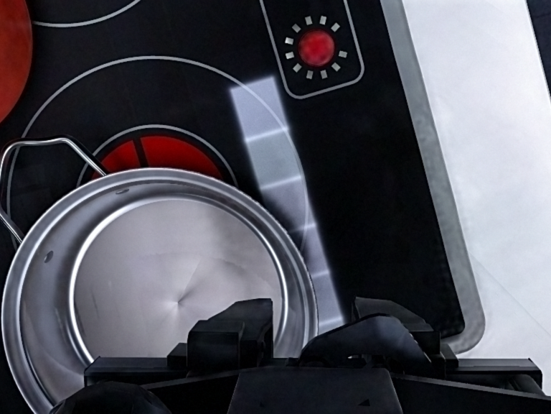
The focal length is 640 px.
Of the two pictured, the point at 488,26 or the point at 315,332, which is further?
the point at 488,26

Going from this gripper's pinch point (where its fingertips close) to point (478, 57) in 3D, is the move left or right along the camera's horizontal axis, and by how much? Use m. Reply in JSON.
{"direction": "right", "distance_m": 0.061}

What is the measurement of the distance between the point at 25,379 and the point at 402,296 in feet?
0.425

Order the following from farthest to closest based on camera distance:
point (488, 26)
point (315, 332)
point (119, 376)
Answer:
point (488, 26)
point (315, 332)
point (119, 376)

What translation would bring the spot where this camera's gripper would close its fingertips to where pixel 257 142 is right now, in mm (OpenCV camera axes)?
(-17, -58, 40)

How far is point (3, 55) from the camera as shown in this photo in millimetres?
197

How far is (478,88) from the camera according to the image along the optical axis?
0.225 metres

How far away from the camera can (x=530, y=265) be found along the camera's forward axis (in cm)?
23.1

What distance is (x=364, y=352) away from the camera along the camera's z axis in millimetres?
129

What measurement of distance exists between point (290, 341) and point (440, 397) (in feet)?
0.362

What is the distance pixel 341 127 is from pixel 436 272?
0.062m

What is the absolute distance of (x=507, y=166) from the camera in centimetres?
22.8

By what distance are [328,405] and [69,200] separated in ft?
0.416

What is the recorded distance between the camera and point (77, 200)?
204mm

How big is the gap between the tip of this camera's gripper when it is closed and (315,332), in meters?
0.016

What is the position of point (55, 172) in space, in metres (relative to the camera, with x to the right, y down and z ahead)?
(-0.078, -0.012, 0.231)

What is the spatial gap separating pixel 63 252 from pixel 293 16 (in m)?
0.114

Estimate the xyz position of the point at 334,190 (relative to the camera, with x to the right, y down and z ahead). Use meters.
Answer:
(0.021, -0.006, 0.227)

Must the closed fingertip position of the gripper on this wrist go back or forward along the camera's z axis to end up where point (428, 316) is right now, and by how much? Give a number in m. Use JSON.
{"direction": "forward", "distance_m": 0.044}

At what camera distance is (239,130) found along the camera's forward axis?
0.226 metres

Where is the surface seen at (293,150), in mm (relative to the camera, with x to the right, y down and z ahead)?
(6, -20, 226)

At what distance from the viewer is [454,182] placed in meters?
0.229

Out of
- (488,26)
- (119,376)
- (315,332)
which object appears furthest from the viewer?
(488,26)

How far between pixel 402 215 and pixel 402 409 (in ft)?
0.374

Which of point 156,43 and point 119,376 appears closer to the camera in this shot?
point 119,376

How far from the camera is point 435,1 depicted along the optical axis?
0.223 meters

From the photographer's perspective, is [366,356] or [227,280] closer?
[366,356]
